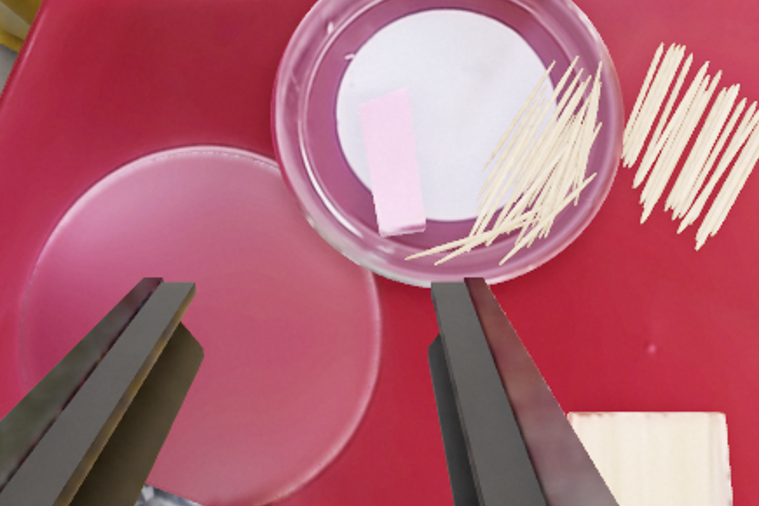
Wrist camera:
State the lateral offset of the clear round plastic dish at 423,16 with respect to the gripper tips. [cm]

Right: 3.7 cm.

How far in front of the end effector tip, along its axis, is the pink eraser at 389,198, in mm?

101 mm.

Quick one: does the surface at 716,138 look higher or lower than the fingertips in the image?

Higher.

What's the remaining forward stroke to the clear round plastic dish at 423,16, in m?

0.151 m.

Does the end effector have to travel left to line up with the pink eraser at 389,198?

No.

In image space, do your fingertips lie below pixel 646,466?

No.

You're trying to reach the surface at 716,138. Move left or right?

Right.

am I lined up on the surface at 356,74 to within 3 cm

No.

